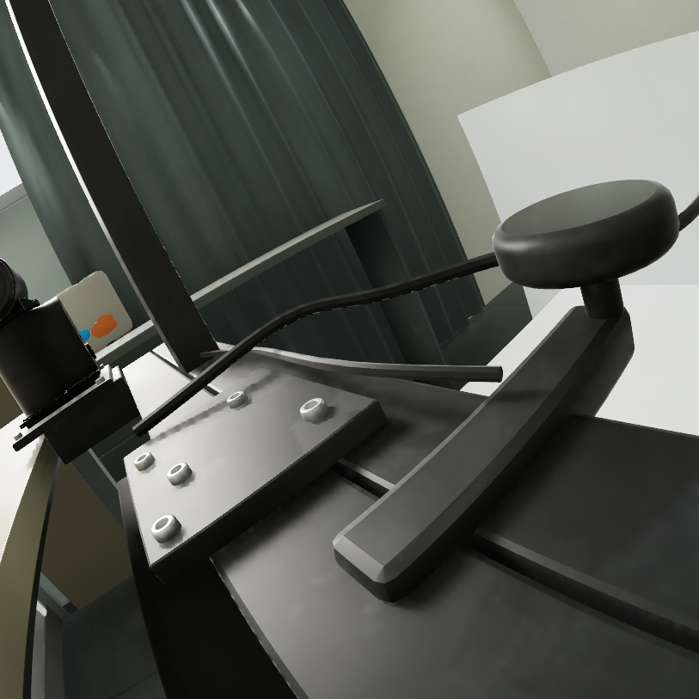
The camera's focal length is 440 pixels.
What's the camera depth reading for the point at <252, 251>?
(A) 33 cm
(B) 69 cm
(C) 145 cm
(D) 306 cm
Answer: C
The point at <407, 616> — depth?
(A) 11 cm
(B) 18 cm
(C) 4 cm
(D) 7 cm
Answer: D
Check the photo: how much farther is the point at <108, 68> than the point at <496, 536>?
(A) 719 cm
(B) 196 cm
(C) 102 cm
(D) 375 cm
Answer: C
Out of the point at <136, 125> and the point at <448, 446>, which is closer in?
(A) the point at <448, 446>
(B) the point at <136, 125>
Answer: A
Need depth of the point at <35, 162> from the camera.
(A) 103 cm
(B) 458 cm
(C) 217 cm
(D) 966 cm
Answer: A
